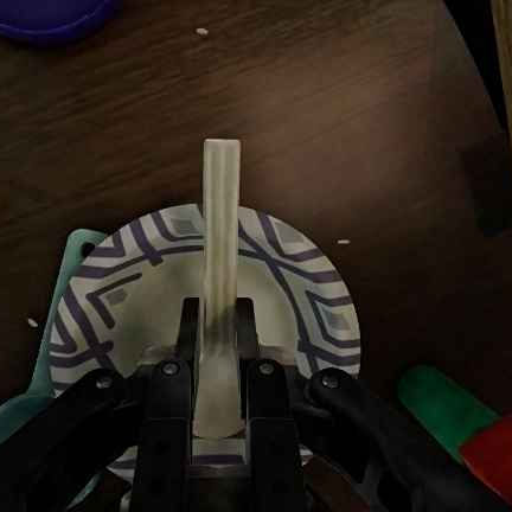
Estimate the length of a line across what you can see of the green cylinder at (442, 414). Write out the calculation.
Real size ≈ 2.9 cm
Edges: (429, 432), (464, 388)
Size in the image = √((464 − 429)² + (432 − 388)²) = 56 px
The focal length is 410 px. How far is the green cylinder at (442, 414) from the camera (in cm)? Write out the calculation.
Distance from the camera = focal length × real size ÷ size in the image = 410 × 2.9 ÷ 56 = 21.2 cm
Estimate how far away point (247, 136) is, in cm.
21.8
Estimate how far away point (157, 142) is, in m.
0.217
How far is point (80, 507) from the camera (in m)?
0.249
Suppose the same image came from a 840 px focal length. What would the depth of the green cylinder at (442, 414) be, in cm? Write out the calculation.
Distance from the camera = focal length × real size ÷ size in the image = 840 × 2.9 ÷ 56 = 43.5 cm
